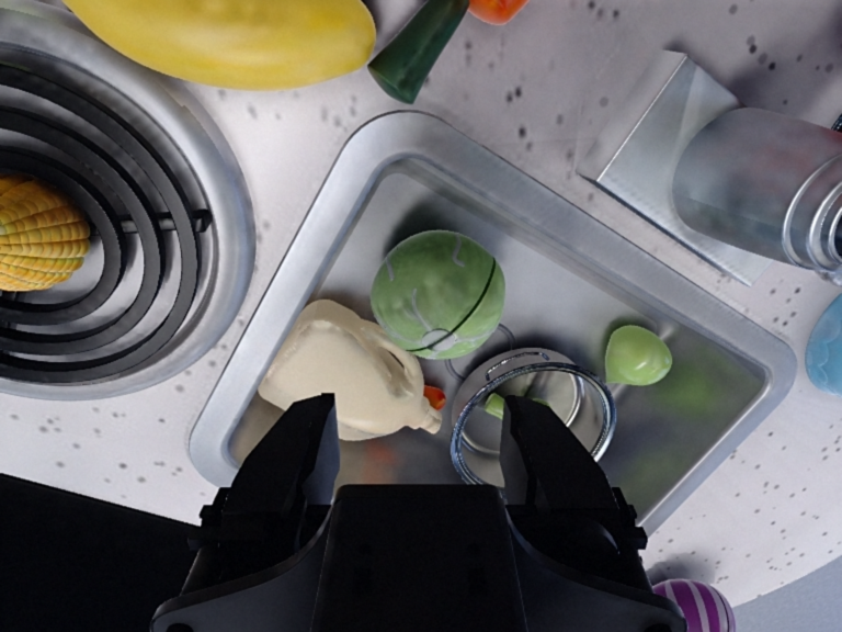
spatial distance the green cabbage near x=440, y=272 to the orange carrot near x=410, y=68 (millimeters) ... 93
the green cabbage near x=440, y=272 width estimate (millimeters) ... 61
depth to the orange carrot near x=410, y=68 (millimeters) ... 159
